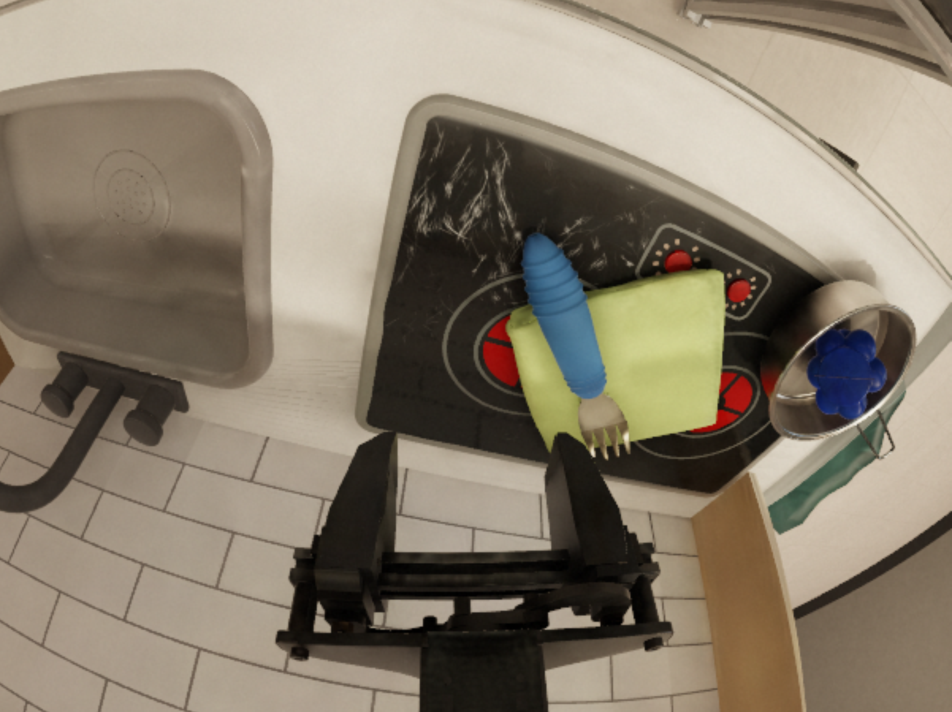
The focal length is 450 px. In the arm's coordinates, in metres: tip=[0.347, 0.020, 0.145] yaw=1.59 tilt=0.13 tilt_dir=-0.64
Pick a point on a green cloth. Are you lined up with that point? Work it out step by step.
Green cloth: pixel (661, 323)
Where the gripper would land: (478, 311)
Error right in the picture ≈ 0.080 m
Error up in the picture ≈ 0.009 m (measured in the arm's xy plane; from this camera angle, the point appears below the landing spot)
Picture right, in the arm's axes = (cos(yaw), sin(yaw)) = (cos(1.59), sin(1.59)) = (-0.019, 1.000)
Picture up, in the arm's axes = (-sin(yaw), cos(yaw)) = (-1.000, -0.019)
Move = error right × picture right + error up × picture up = 0.080 × (-0.019, 1.000) + 0.009 × (-1.000, -0.019) = (-0.011, 0.080) m
New position = tip + move = (0.347, 0.020) + (-0.011, 0.080) = (0.336, 0.100) m
Length of the move = √((-0.011)² + 0.080²) = 0.081 m
Lined up (within 0.02 m)? 0.081 ≥ 0.02, so no
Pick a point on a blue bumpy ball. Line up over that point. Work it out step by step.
Blue bumpy ball: pixel (835, 383)
Where the gripper would land: (478, 311)
Error right in the picture ≈ 0.184 m
Error up in the picture ≈ 0.003 m
Picture right, in the arm's axes = (cos(yaw), sin(yaw)) = (cos(1.59), sin(1.59)) = (-0.019, 1.000)
Picture up, in the arm's axes = (-sin(yaw), cos(yaw)) = (-1.000, -0.019)
Move = error right × picture right + error up × picture up = 0.184 × (-0.019, 1.000) + 0.003 × (-1.000, -0.019) = (-0.006, 0.184) m
New position = tip + move = (0.347, 0.020) + (-0.006, 0.184) = (0.341, 0.204) m
Length of the move = √((-0.006)² + 0.184²) = 0.184 m
Lined up to begin with (within 0.02 m)? 0.184 ≥ 0.02, so no
